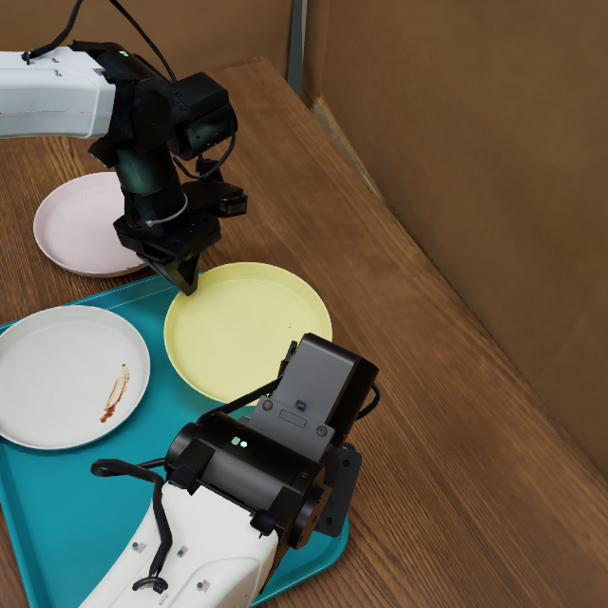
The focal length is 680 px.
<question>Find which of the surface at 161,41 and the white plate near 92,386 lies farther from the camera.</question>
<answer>the surface at 161,41</answer>
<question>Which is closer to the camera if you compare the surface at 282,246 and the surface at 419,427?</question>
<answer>the surface at 419,427</answer>
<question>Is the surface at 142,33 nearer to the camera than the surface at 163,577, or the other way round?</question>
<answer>the surface at 163,577</answer>
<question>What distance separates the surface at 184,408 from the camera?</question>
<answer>about 761 millimetres</answer>
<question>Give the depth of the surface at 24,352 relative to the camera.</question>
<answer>about 782 millimetres</answer>
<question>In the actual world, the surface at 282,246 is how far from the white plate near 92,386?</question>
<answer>about 314 millimetres</answer>
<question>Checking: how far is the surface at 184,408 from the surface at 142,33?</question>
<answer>about 406 millimetres</answer>
